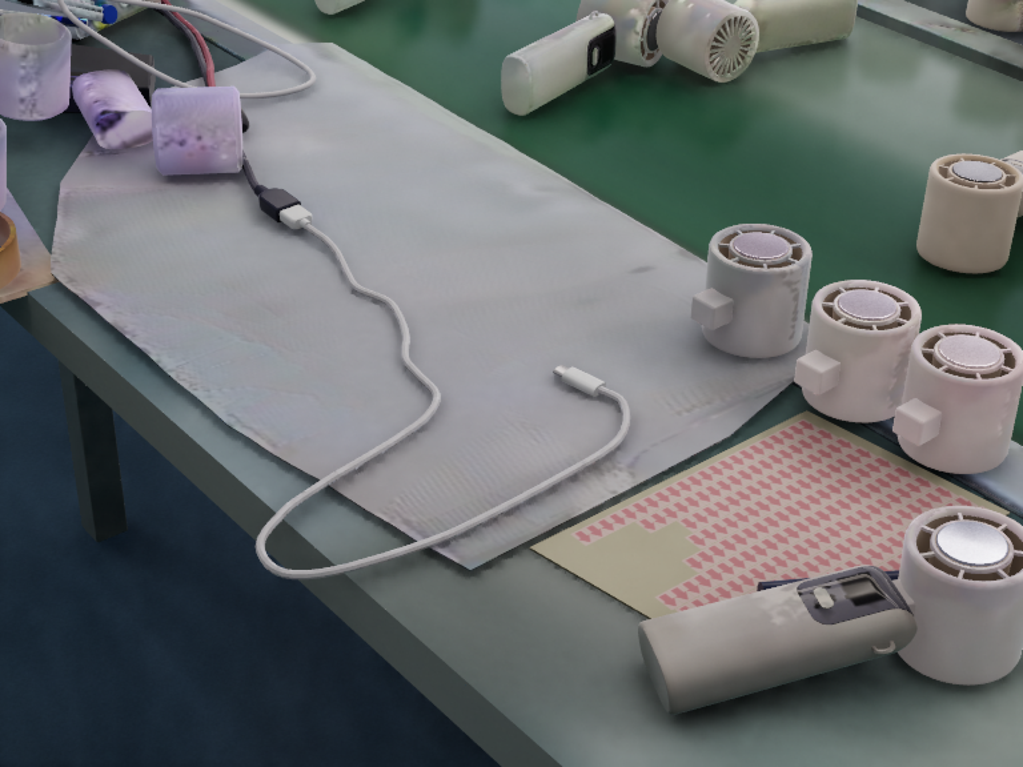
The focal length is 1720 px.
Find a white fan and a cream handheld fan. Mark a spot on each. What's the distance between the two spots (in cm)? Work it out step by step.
White fan: at (589, 44), depth ≈ 123.0 cm
Cream handheld fan: at (953, 227), depth ≈ 101.4 cm
Difference across the image ≈ 25.3 cm
Depth difference = 123.0 - 101.4 = 21.6 cm
Distance = sqrt(difference across the image^2 + depth difference^2) = sqrt(25.3^2 + 21.6^2) = 33.3 cm
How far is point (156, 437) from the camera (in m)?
0.90
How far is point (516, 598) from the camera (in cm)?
76.4
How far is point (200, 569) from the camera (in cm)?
194.9
